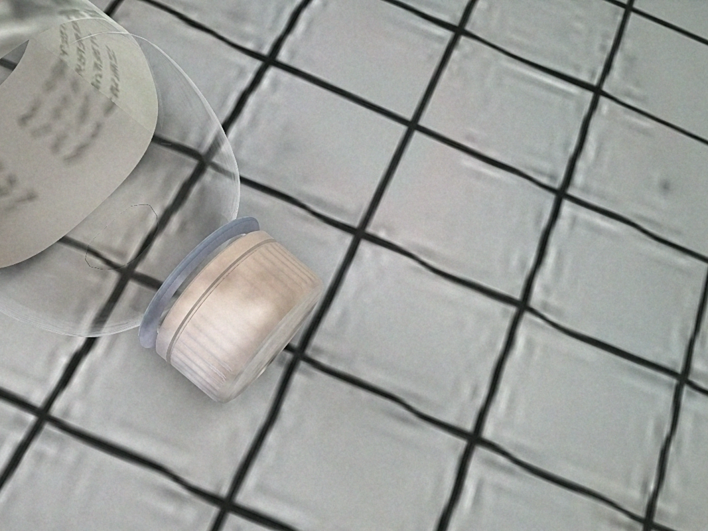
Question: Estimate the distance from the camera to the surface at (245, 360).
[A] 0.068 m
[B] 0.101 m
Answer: [B]

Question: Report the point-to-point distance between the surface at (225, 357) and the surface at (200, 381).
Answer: 0.009 m.

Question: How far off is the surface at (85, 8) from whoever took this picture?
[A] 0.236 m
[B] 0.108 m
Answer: [B]

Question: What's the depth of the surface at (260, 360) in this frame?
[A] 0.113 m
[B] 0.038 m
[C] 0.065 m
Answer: [A]

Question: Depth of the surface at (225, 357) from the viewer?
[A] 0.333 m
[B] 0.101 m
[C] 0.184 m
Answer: [B]

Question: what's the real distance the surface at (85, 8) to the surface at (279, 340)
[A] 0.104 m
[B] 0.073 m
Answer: [B]

